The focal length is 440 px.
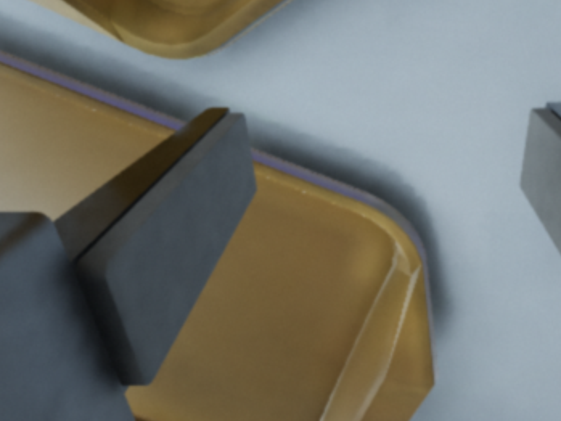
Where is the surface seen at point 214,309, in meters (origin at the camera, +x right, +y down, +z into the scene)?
(-0.031, 0.054, 0.266)

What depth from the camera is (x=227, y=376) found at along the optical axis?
0.31 m

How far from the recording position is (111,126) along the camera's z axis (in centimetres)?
21.0

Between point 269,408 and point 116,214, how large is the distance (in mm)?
291

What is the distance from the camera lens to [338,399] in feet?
0.85

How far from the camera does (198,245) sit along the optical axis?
0.224 feet

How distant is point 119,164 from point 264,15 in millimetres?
116

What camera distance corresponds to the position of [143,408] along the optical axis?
0.39 m

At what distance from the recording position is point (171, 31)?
0.516ft

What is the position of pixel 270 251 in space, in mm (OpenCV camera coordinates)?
(-1, 19, 218)

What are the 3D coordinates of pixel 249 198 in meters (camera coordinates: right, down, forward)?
(-0.004, -0.003, 0.091)

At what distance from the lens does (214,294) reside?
25.8 centimetres

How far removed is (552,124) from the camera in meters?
0.07

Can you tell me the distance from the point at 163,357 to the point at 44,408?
1.5 cm

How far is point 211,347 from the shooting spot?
0.962ft
